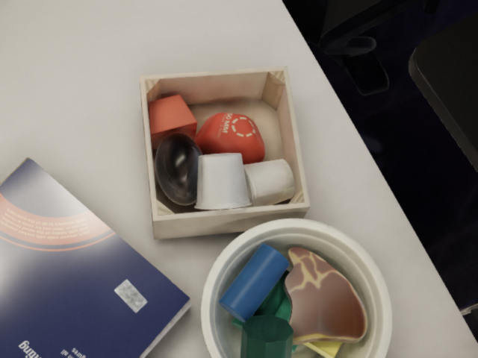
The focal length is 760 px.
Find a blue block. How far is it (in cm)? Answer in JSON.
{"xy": [253, 285], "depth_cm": 61.0}
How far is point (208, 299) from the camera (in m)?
0.603
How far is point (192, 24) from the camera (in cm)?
75.1
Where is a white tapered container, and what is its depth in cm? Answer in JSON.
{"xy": [213, 192], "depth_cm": 62.8}
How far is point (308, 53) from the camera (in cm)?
75.3
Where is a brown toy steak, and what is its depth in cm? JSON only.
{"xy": [309, 299], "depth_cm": 62.4}
